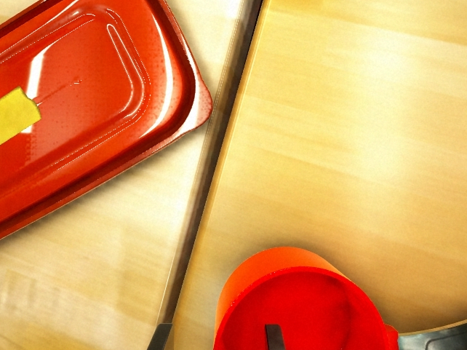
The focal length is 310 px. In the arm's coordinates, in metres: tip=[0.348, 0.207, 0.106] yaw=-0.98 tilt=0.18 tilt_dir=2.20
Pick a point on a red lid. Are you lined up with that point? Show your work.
Red lid: pixel (76, 116)
Spot straight below the gripper: (230, 316)
Error right in the picture: about -0.090 m
Error up in the picture: about 0.103 m
Picture right, in the arm's axes = (cos(yaw), sin(yaw)) = (cos(-0.98), sin(-0.98)) = (0.557, -0.830)
Picture up, in the arm's axes = (-sin(yaw), cos(yaw)) = (0.830, 0.557)
Move = error right * picture right + error up * picture up = -0.090 * (0.557, -0.830) + 0.103 * (0.830, 0.557) = (0.035, 0.132) m
Target = tip + move = (0.348, 0.207) + (0.035, 0.132) = (0.383, 0.339) m
Length of the move = sqrt(0.035^2 + 0.132^2) = 0.137 m
Lined up (within 0.02 m)? 0.137 >= 0.02, so no
